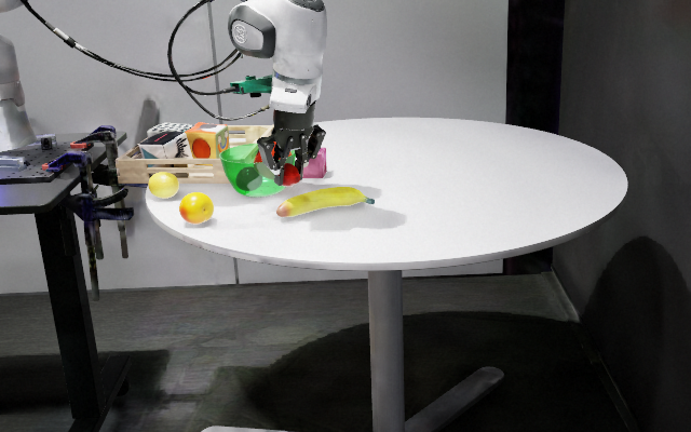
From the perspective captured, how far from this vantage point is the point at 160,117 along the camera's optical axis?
2.695m

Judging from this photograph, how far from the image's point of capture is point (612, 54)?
2093mm

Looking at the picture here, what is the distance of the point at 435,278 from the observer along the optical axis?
2.924 metres

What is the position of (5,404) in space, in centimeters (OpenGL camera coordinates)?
(-96.7, -53.6, -223.4)

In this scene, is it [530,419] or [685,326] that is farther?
[530,419]

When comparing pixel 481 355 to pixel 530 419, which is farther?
pixel 481 355

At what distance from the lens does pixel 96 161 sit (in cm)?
176.9

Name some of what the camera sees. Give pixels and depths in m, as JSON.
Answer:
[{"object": "yellow fruit", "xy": [192, 202], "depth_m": 1.400}, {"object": "patterned cube", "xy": [158, 149], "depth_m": 1.658}, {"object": "lemon", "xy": [166, 185], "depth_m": 1.548}, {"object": "yellow banana", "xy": [339, 194], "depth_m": 1.470}]

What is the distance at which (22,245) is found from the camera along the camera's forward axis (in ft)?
9.344

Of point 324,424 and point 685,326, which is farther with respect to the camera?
point 324,424

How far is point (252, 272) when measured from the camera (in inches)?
114.20

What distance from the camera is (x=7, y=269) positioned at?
2879mm

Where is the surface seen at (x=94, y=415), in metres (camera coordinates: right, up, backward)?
(-0.625, -0.496, -1.952)

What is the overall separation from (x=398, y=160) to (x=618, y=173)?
468 mm

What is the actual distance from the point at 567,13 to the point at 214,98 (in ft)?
3.951

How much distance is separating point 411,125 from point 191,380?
990mm

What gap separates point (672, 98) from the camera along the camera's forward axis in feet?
5.551

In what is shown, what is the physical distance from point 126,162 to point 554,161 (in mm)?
921
